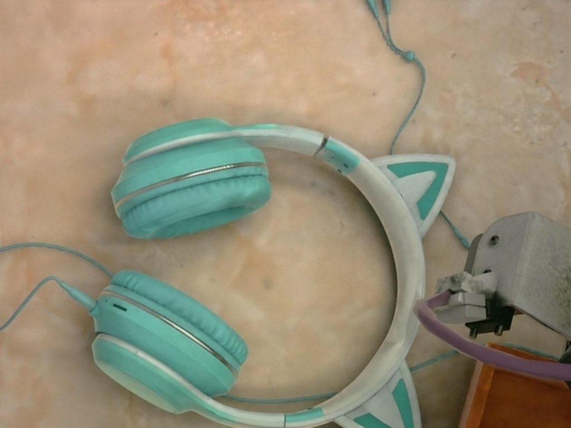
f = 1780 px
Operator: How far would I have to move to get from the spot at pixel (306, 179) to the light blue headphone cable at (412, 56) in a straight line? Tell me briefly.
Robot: approx 10.0 centimeters
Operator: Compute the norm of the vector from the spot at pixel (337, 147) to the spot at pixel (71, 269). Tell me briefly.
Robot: Roughly 17.3 centimeters in a straight line.
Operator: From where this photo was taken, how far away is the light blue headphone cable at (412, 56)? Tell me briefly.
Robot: The light blue headphone cable at (412, 56) sits about 107.8 centimeters away.
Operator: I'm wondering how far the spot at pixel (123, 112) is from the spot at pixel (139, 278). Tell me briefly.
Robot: My estimate is 13.7 centimeters.
